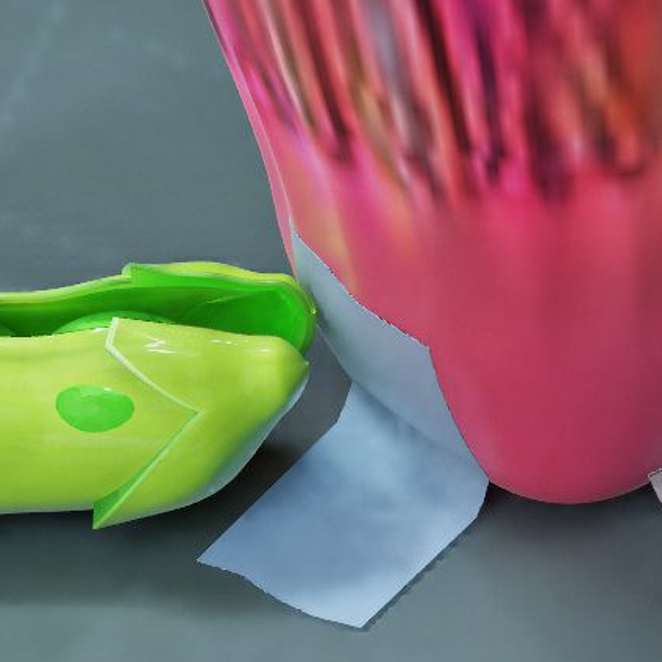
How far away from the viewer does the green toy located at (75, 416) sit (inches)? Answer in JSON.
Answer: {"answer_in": 23.4}
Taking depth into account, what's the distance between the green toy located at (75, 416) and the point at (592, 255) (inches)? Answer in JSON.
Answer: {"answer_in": 2.8}
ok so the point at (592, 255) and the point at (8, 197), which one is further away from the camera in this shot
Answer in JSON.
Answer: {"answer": "point at (8, 197)"}
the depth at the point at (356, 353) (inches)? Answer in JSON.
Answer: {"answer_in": 23.5}
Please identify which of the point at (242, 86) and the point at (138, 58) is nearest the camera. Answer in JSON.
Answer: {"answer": "point at (242, 86)"}
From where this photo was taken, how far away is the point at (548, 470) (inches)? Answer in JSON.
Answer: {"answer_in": 23.5}
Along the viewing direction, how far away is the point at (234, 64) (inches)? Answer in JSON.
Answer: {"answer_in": 22.9}
